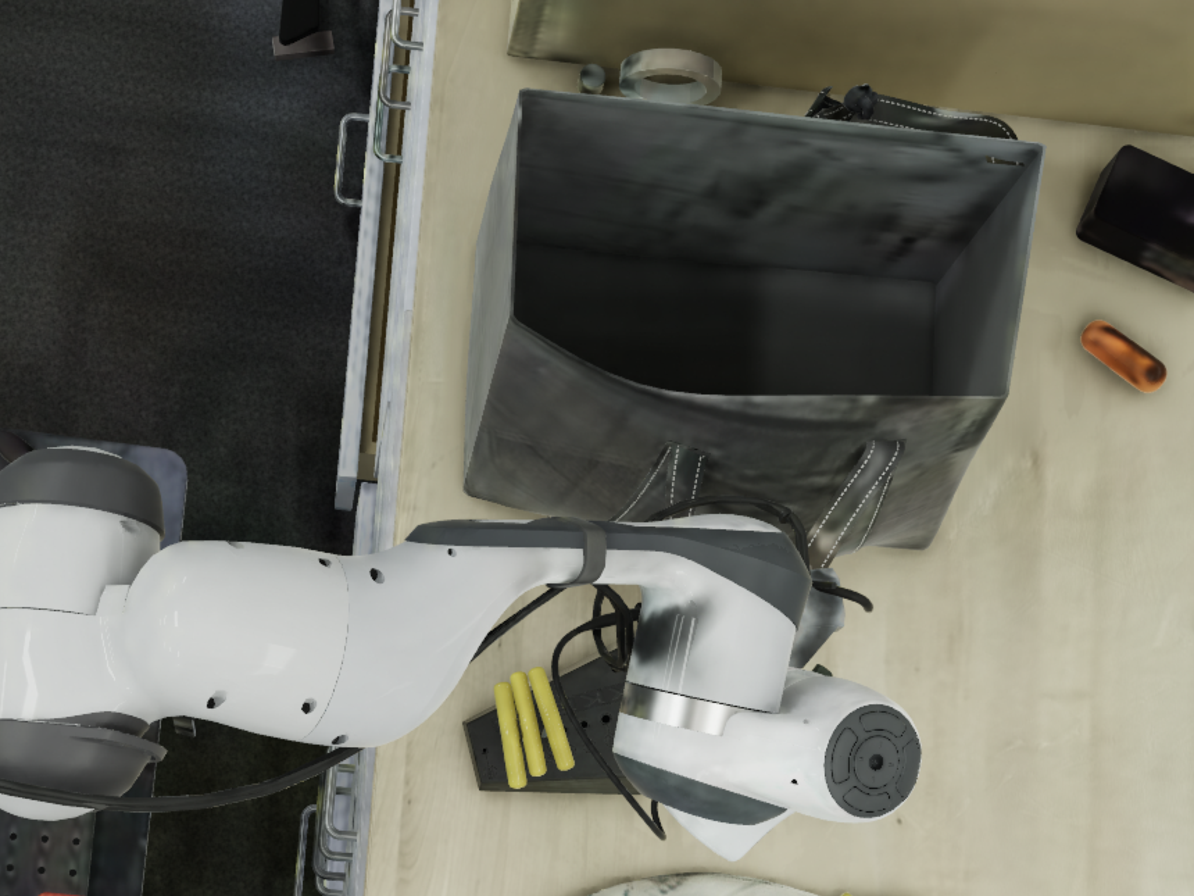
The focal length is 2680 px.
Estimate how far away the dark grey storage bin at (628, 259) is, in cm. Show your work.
Real span ≈ 41.0 cm
Opposite edges: (474, 270), (1014, 353)
Span in pixels = √((1014 − 474)² + (353 − 270)²) = 546 px
Distance = focal length × real span / span in pixels = 2680 × 41.0 / 546 = 201.2 cm
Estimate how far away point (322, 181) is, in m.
3.155
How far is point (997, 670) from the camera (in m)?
2.171
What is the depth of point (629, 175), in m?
2.056
